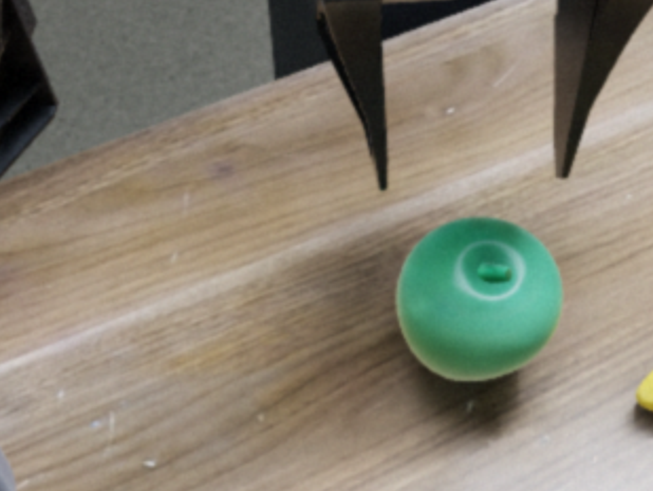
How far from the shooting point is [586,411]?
52.9cm

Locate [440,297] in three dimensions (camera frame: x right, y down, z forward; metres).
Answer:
(0.047, 0.021, 0.482)

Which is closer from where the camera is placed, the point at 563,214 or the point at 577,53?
the point at 577,53

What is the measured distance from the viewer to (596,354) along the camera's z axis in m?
0.546

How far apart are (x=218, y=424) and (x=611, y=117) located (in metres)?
0.270

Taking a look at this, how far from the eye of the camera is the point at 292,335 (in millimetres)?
556

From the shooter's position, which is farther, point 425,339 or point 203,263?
point 203,263

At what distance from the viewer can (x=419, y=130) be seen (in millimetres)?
628

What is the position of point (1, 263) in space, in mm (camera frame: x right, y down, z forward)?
(-162, 9, 585)

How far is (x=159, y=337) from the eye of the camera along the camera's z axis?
0.557 meters

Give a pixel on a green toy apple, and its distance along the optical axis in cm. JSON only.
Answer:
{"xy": [472, 274], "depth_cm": 48.4}

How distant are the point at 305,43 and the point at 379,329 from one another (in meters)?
0.453

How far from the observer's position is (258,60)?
1874 millimetres

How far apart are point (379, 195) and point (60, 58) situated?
1.394 metres

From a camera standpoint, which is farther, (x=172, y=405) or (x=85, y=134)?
(x=85, y=134)

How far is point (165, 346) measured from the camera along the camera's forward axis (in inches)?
21.83

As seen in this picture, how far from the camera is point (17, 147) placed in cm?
51.2

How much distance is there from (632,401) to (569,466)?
0.148 ft
